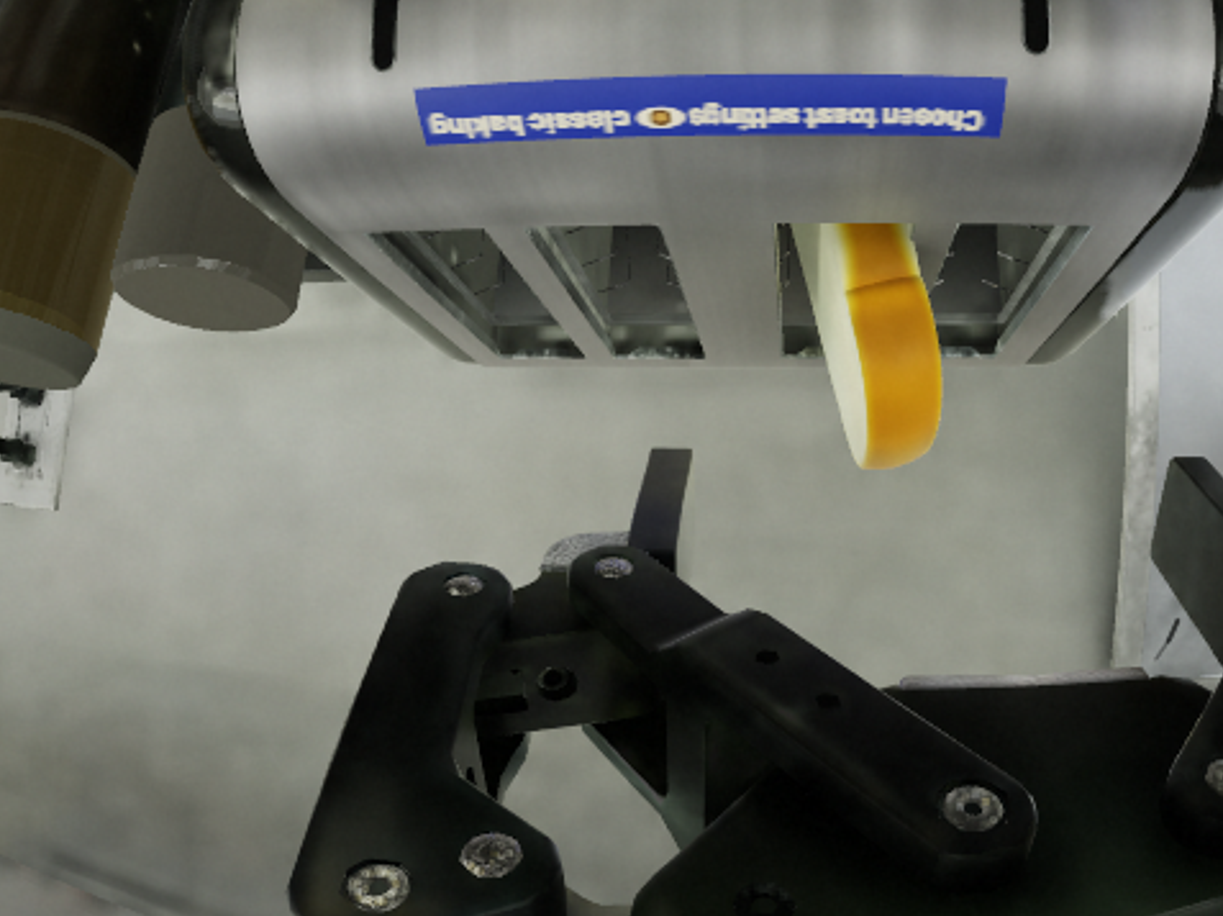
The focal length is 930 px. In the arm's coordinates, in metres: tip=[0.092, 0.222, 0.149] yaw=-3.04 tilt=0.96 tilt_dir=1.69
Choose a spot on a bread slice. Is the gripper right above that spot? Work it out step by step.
Bread slice: pixel (837, 260)
Where the gripper would land: (909, 129)
Gap right in the picture: about -0.012 m
Gap up in the picture: about -0.055 m
Picture right, in the arm's axes = (cos(yaw), sin(yaw)) = (cos(-3.04), sin(-3.04)) = (-0.995, -0.101)
Picture up, in the arm's axes = (-sin(yaw), cos(yaw)) = (0.101, -0.995)
Move = gap right * picture right + gap up * picture up = -0.012 * (-0.995, -0.101) + (-0.055) * (0.101, -0.995) = (0.006, 0.056) m
Target = tip + move = (0.092, 0.222) + (0.006, 0.056) = (0.098, 0.278) m
Length of the move = sqrt(0.006^2 + 0.056^2) = 0.056 m
Lined up (within 0.02 m)? 0.056 >= 0.02, so no
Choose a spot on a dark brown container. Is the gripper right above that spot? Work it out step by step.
Dark brown container: pixel (124, 11)
Where the gripper would land: (909, 129)
Gap right in the picture: about -0.325 m
Gap up in the picture: about -0.111 m (measured in the arm's xy plane; from this camera angle, the point appears above the landing spot)
Picture right, in the arm's axes = (cos(yaw), sin(yaw)) = (cos(-3.04), sin(-3.04)) = (-0.995, -0.101)
Picture up, in the arm's axes = (-sin(yaw), cos(yaw)) = (0.101, -0.995)
Move = gap right * picture right + gap up * picture up = -0.325 * (-0.995, -0.101) + (-0.111) * (0.101, -0.995) = (0.312, 0.143) m
Target = tip + move = (0.092, 0.222) + (0.312, 0.143) = (0.404, 0.365) m
Length of the move = sqrt(0.312^2 + 0.143^2) = 0.343 m
Lined up (within 0.02 m)? 0.343 >= 0.02, so no
